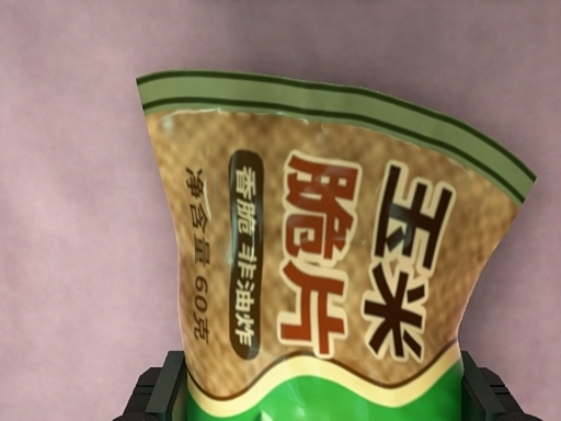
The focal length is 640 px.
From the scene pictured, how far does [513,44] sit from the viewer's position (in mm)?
185

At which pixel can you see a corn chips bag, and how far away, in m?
[370,280], 0.156 m

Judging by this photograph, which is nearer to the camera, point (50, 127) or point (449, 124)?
point (449, 124)

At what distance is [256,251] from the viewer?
0.518ft

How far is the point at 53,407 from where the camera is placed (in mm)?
237

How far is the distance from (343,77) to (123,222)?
0.09 meters

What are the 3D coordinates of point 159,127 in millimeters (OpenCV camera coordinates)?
(-32, -22, 168)

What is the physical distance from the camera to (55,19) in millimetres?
197

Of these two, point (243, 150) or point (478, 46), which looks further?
point (478, 46)

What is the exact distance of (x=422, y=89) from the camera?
19.2 cm

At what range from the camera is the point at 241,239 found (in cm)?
16.0

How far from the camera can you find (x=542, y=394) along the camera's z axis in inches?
8.49

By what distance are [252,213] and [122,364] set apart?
0.10 meters

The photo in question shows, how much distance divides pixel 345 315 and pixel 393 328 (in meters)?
0.01

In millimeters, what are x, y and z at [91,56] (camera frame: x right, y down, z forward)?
(-58, -48, 199)

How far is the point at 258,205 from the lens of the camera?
0.16m

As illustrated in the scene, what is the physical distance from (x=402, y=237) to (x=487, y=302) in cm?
6.6

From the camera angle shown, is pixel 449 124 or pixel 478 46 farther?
pixel 478 46
